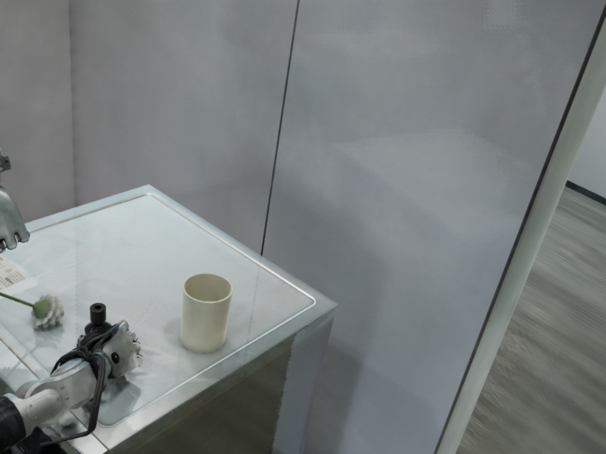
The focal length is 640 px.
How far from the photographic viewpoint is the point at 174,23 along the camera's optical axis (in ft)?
6.107

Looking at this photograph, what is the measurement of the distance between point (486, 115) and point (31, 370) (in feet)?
2.898

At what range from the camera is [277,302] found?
4.077ft

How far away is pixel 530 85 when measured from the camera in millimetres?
1094

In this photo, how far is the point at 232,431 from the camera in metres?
1.155

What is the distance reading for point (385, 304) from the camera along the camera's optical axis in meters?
1.488

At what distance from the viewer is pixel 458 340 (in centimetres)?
134.9

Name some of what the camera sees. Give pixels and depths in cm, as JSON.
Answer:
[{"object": "cup", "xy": [216, 290], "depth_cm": 111.2}, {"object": "artificial flower", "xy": [52, 309], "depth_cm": 106.2}]

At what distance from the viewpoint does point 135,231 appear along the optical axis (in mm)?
1378

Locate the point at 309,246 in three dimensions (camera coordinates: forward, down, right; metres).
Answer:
(1.647, 0.051, 0.016)

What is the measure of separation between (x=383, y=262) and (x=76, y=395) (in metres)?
0.798

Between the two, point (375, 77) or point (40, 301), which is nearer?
point (40, 301)

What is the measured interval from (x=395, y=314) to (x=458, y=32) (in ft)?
2.082

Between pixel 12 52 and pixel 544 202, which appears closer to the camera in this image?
pixel 544 202

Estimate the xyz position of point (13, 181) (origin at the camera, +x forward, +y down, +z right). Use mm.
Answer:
(2545, -182, -1144)

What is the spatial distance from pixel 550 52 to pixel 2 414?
3.158 feet

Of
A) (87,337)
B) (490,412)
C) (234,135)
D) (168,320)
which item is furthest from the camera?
(490,412)

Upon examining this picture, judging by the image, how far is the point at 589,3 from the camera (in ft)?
3.248
